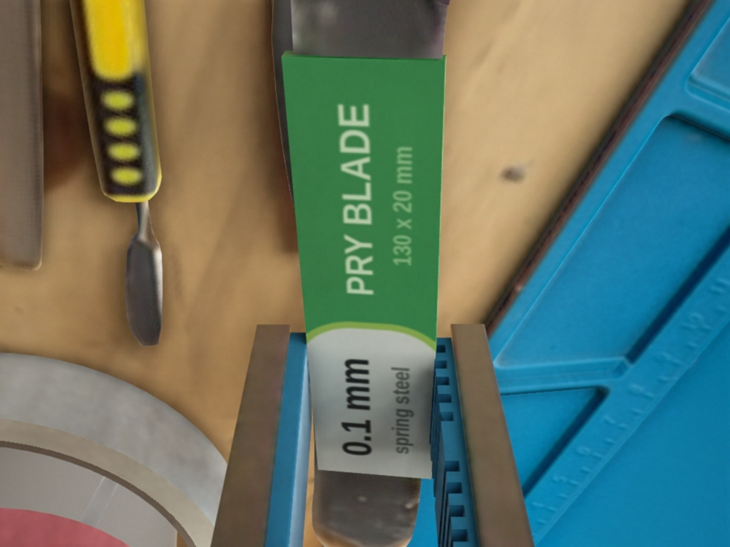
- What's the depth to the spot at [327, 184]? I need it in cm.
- 12 cm
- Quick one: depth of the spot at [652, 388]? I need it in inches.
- 7 in
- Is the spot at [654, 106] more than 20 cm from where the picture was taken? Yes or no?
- no
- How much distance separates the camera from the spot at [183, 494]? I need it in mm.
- 175 mm
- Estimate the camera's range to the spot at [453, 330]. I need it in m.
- 0.14 m
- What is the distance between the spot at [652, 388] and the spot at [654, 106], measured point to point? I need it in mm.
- 65 mm
